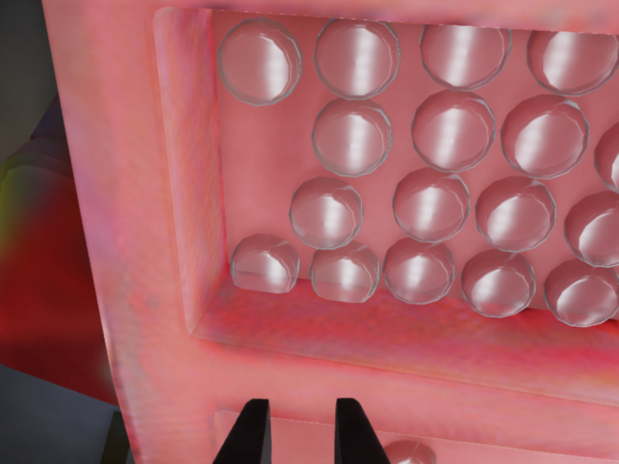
(1) What's the left-right separation from the fingertips to the point at (471, 184)? Use cm.
Solution: 3 cm to the right
(2) Distance between end-effector fingertips and the clear bead at pixel (319, 225)? Use cm.
Solution: 4 cm
(3) gripper pushed 6 cm where it points... still short of the point at (471, 184)? (yes/no)
Solution: No
(4) How far past the fingertips, in the pointing direction, is the point at (146, 110)? Use cm.
Solution: 2 cm
